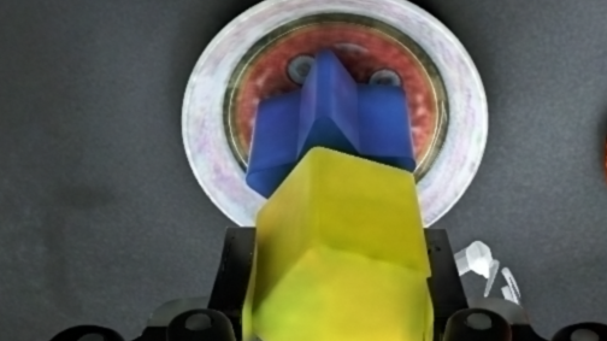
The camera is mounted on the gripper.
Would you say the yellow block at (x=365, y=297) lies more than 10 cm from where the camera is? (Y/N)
Y
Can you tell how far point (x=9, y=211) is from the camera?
approx. 29.2 cm
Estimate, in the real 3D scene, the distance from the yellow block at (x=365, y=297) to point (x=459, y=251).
approx. 11.5 cm
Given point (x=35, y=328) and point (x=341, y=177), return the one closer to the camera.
point (x=341, y=177)
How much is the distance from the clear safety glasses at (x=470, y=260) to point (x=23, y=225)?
approx. 14.4 cm
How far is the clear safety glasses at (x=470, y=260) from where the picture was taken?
approx. 29.1 cm
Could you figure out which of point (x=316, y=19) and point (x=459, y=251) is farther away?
point (x=459, y=251)
